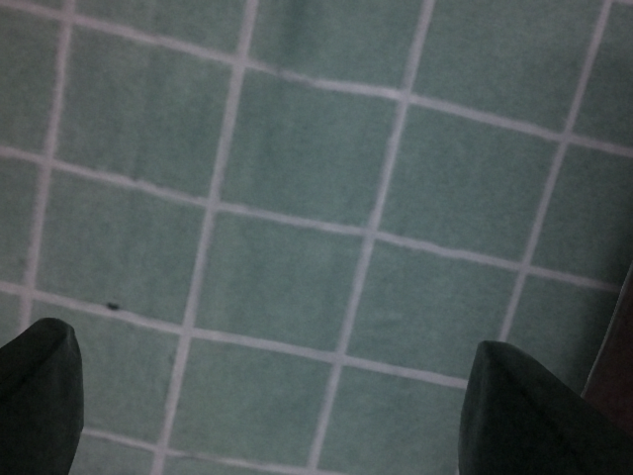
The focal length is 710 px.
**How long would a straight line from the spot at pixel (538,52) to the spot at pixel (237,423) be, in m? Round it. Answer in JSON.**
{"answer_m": 0.14}

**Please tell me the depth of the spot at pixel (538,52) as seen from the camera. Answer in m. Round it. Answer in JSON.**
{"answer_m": 0.19}

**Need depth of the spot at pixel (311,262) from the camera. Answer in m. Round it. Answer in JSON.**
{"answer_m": 0.21}

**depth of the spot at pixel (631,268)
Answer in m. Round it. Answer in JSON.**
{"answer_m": 0.20}

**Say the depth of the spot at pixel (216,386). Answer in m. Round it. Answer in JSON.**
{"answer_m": 0.21}

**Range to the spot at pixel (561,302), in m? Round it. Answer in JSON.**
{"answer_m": 0.21}

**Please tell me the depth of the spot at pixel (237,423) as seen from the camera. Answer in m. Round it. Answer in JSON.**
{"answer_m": 0.22}

